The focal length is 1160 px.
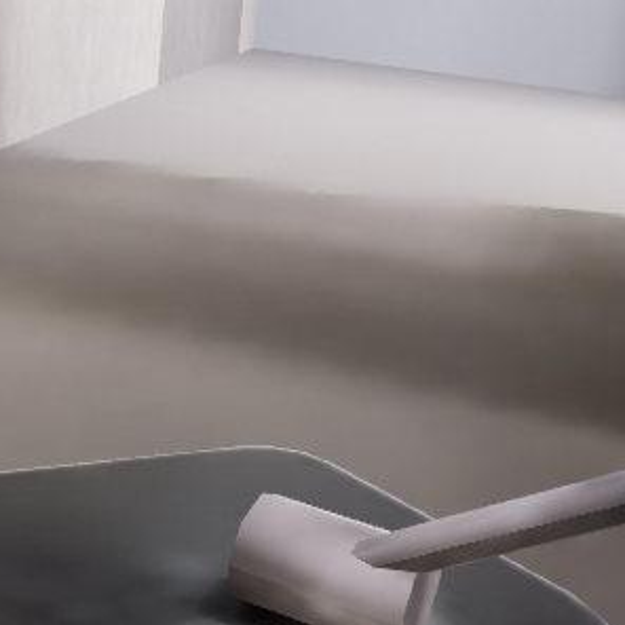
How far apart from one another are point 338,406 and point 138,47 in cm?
94.6

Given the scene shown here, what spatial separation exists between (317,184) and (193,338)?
1.356 ft

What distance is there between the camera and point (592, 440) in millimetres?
378

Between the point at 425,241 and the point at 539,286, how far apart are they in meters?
0.093

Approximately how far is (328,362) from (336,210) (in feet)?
1.060

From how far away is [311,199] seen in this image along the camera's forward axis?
0.757m

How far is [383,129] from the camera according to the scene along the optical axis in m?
1.253

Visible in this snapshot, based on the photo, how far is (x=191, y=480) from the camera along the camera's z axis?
0.701ft

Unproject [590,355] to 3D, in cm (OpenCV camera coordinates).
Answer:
(11.2, 1.8, 47.9)

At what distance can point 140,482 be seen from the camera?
20.9cm

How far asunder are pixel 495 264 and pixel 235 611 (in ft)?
1.576

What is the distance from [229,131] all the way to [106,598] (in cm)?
90.8

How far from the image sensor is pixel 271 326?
0.454m

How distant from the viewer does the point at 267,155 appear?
3.069 ft

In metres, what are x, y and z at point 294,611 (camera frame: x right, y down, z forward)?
(-0.003, 0.043, 0.165)

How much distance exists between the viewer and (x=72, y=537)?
0.606 ft

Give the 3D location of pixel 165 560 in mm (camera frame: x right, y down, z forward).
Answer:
(-23, 39, 182)

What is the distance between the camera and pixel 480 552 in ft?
0.507
